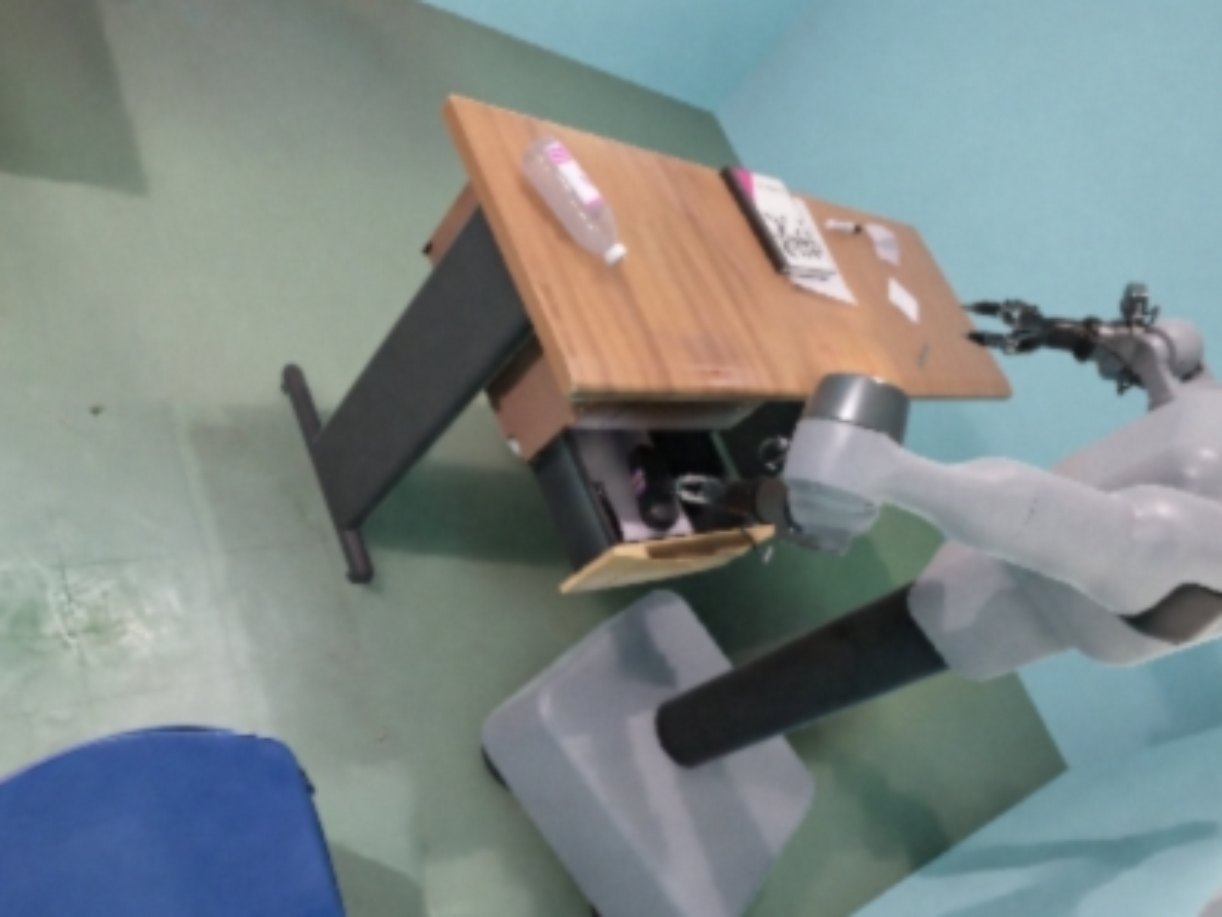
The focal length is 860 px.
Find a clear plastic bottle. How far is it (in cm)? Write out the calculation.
Pixel: (581, 202)
Endpoints: (531, 142), (610, 248)
Span in pixels = √((610 - 531)² + (248 - 142)²) = 132 px
Actual span ≈ 17.8 cm
Depth = focal length × actual span / span in pixels = 860 × 17.8 / 132 = 116.0 cm
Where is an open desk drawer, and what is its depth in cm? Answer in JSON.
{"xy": [578, 526], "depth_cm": 126.6}
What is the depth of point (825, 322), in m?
1.557
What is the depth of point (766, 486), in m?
1.190
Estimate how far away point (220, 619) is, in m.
1.445
